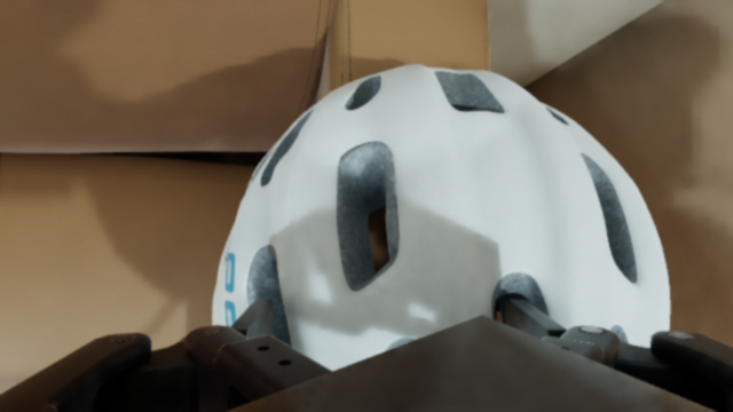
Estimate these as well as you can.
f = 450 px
(1) Give me the depth of the point at <608, 284>. Roughly is fine.
Solution: 6 inches
(2) I need to know which is nearer the camera, the point at <234, 390> or the point at <487, 298>.
Solution: The point at <234, 390>
(3) How far is the point at <608, 284> away from the point at <487, 298>? Roughly is fine.
Solution: 2 inches
(4) Checking: how far is the point at <431, 185> from my camera right now? Roughly is fine.
Solution: 6 inches
(5) Tell me how far into the scene the point at <511, 196> sits, measured from the camera. Roughly is fine.
Solution: 6 inches
